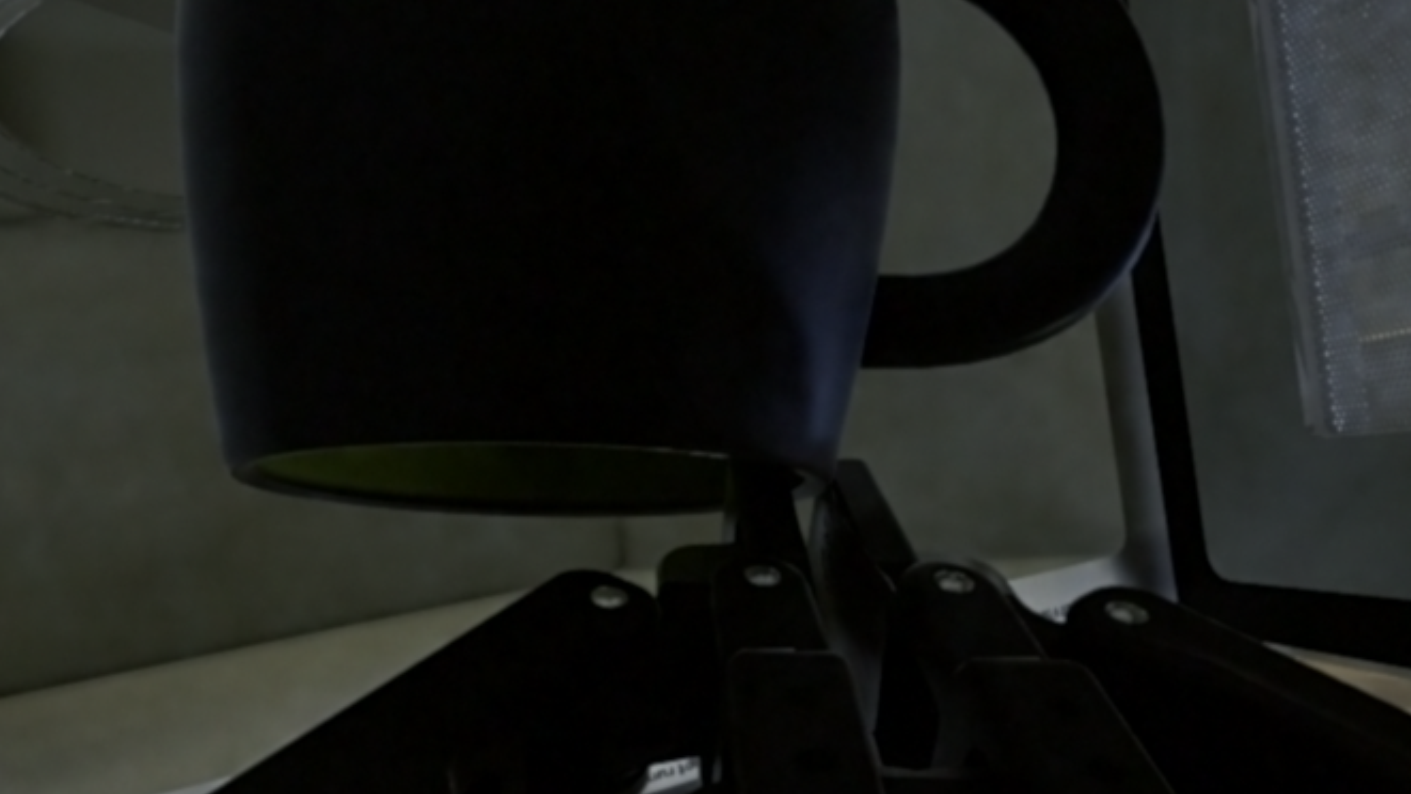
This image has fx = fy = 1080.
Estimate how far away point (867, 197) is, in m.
0.140
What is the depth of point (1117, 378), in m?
0.353
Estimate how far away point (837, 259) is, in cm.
13.6
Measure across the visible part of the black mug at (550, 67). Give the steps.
Real size: about 13.2 cm
Edge pixels: (175, 67), (1154, 67)
Size in the image = 1154 - 175 = 979 px
